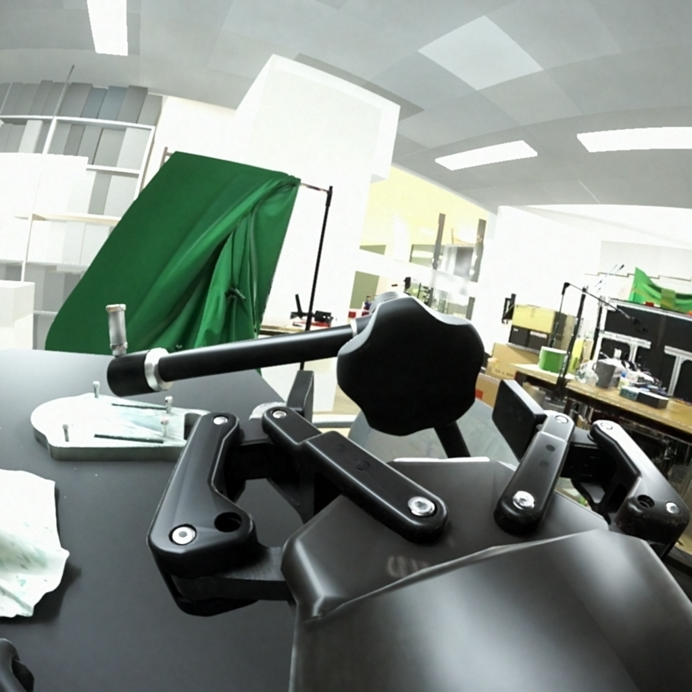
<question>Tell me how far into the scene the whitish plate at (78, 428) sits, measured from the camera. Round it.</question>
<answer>Close to 37 cm.</answer>
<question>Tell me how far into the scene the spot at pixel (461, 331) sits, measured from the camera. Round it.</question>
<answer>Close to 16 cm.</answer>
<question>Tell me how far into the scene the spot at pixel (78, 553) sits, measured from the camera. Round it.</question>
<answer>Close to 21 cm.</answer>
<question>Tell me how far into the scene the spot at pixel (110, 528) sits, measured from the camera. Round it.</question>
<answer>Close to 25 cm.</answer>
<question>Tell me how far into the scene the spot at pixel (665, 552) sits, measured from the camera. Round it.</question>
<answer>Close to 6 cm.</answer>
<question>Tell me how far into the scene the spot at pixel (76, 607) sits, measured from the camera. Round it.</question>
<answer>Close to 16 cm.</answer>
